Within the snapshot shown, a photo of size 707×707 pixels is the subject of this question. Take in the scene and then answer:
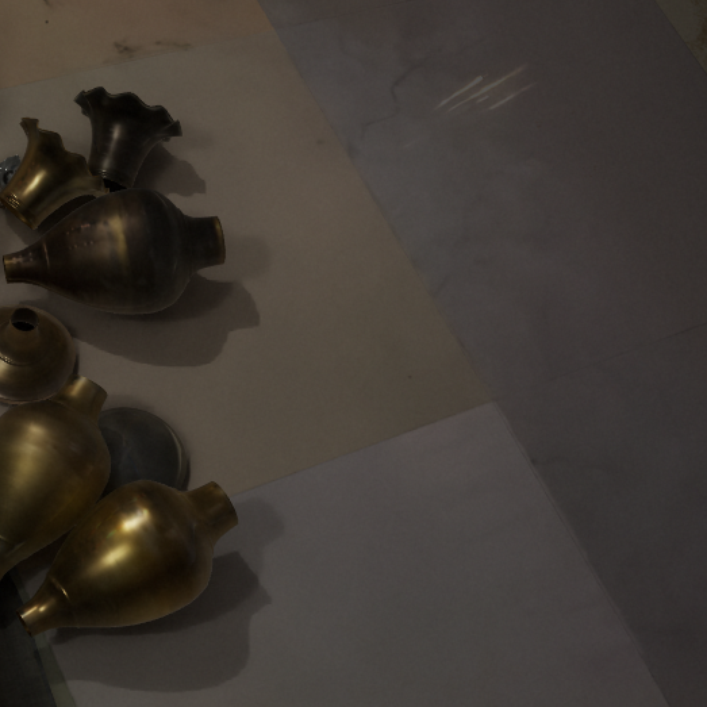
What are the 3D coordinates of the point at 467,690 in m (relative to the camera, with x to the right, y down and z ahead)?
(0.122, 0.360, 1.612)

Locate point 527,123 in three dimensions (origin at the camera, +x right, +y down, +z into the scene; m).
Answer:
(0.236, -0.312, 2.062)

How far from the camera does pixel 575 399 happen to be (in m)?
1.848

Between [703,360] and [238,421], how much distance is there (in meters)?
0.625

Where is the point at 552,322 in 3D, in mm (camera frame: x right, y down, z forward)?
(249, -39, 1899)

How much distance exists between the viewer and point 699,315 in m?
1.972

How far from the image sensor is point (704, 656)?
1.715 metres

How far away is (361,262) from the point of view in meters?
1.864

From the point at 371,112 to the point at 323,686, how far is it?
0.790 meters

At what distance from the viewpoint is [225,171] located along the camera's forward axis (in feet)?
6.160

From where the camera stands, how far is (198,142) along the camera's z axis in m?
1.889

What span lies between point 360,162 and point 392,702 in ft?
2.336

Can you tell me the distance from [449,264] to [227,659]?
0.605m

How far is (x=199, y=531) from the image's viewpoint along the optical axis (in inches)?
58.45

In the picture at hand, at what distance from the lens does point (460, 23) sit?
2.124m

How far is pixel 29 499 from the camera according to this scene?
1.469 m

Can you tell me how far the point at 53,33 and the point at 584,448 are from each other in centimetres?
84.4
